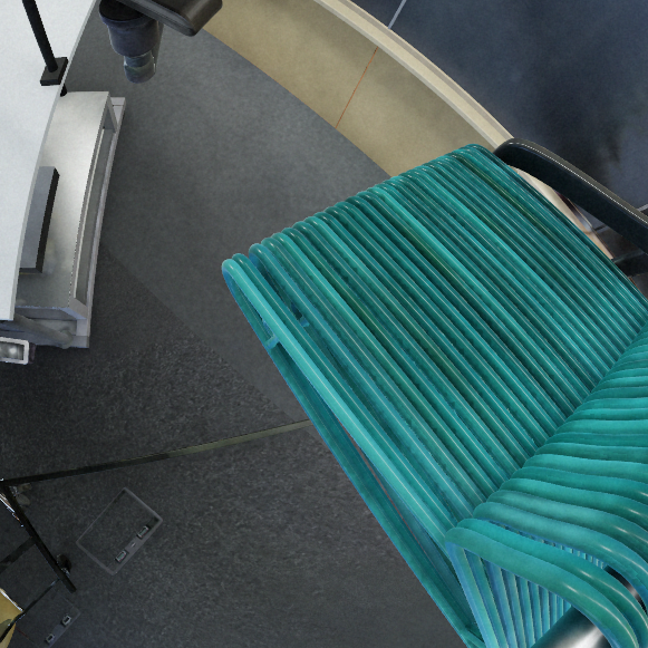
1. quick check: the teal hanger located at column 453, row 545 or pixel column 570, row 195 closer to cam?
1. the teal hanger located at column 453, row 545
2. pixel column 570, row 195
1
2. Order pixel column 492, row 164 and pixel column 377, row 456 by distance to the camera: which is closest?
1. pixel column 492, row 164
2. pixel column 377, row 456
2
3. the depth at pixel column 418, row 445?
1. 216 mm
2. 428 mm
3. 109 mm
1
